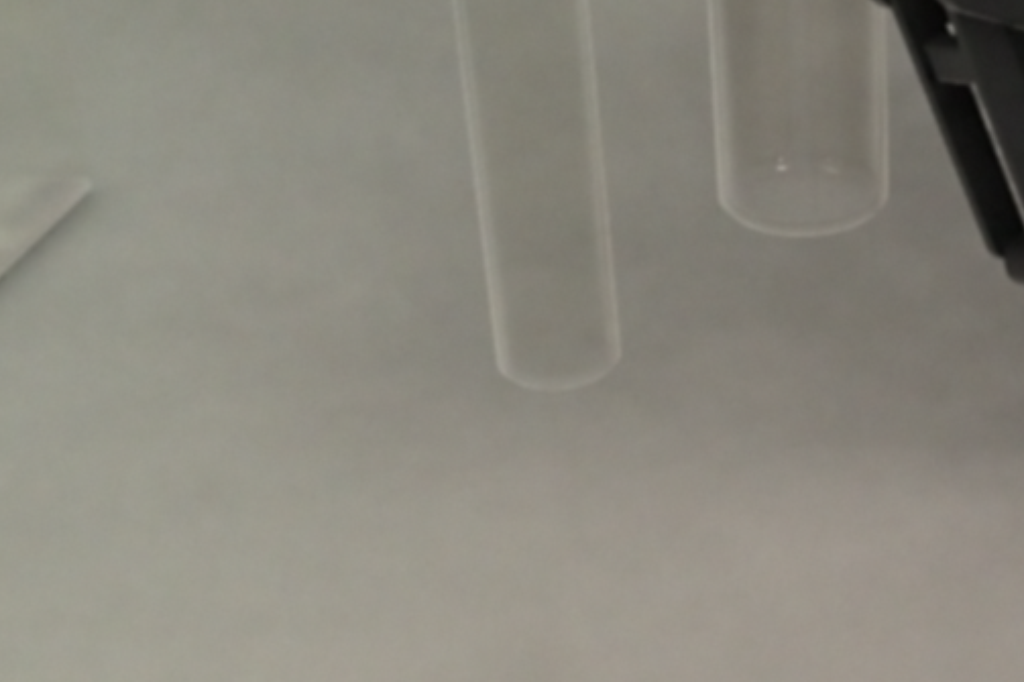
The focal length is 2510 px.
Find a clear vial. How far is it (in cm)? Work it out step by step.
Location: (522, 196)
Edges: (474, 183), (604, 169)
Span in the image = √((604 − 474)² + (183 − 169)²) = 131 px
Physical span ≈ 2.1 cm
Distance from the camera = focal length × physical span ÷ span in the image = 2510 × 2.1 ÷ 131 = 40.2 cm
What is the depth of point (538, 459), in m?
0.395
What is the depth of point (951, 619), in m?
0.350
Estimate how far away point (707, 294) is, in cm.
44.2
